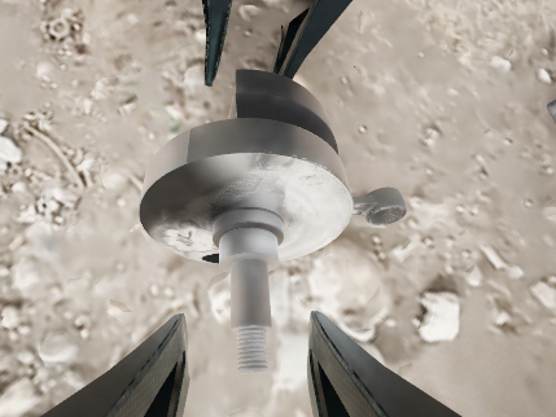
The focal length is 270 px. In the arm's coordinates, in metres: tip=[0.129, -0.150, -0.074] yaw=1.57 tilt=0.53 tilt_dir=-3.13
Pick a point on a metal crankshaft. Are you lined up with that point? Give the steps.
Metal crankshaft: pixel (259, 193)
Where the gripper would land: (246, 326)
Gap right in the image ≈ 0.006 m
Gap up in the image ≈ 0.050 m
Image right, in the arm's axes = (cos(yaw), sin(yaw)) = (cos(1.57), sin(1.57)) = (0.001, 1.000)
Image up, in the arm's axes = (-sin(yaw), cos(yaw)) = (-1.000, 0.001)
Move = gap right * image right + gap up * image up = 0.006 * (0.001, 1.000) + 0.050 * (-1.000, 0.001) = (-0.050, 0.006) m
New position = tip + move = (0.129, -0.150) + (-0.050, 0.006) = (0.079, -0.144) m
Length of the move = sqrt((-0.050)^2 + 0.006^2) = 0.050 m
Lined up (within 0.02 m)? 0.050 >= 0.02, so no
